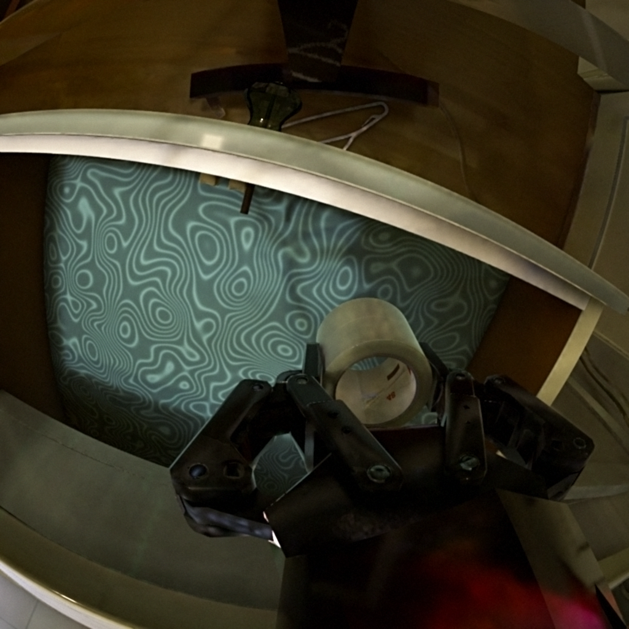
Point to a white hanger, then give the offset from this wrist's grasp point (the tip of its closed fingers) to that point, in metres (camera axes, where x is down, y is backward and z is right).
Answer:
[376,116], offset (-0.577, -0.576, 0.144)

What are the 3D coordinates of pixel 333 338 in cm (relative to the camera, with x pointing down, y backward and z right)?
(1.2, -15.0, 0.9)

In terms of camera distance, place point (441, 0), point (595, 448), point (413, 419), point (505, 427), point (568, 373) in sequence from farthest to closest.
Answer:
1. point (441, 0)
2. point (595, 448)
3. point (413, 419)
4. point (568, 373)
5. point (505, 427)

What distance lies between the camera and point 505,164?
0.79m

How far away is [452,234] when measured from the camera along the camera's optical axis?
12.5 centimetres

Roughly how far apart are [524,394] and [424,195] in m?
0.09

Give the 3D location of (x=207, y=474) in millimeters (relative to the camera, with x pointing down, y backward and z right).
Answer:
(44, -76, -30)

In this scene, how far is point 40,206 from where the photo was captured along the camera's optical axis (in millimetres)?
186

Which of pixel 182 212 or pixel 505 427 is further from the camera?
pixel 182 212

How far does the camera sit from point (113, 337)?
24.0 cm

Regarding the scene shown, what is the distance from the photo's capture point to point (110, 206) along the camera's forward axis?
19.7cm

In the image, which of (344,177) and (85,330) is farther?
(85,330)

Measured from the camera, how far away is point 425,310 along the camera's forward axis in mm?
229

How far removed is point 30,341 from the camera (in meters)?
0.21

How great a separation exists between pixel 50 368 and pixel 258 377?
23.5 cm

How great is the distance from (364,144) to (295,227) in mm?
731

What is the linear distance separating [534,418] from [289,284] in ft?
0.57

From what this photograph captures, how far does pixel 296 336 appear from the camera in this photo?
0.781ft
